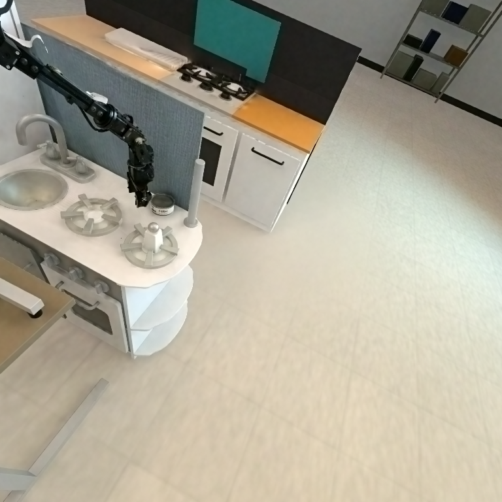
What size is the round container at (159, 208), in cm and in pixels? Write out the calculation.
Real span ≈ 6.2 cm
Opposite edges: (151, 204), (174, 204)
Span in the image = 174 - 151 = 23 px
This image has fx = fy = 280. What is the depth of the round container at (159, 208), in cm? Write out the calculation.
Distance = focal length × real span / span in the image = 280 × 6.2 / 23 = 75.5 cm
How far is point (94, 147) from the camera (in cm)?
80.1
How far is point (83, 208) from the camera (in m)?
0.725
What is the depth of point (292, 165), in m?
1.265
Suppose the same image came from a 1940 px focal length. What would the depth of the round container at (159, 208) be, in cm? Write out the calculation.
Distance = focal length × real span / span in the image = 1940 × 6.2 / 23 = 523.0 cm
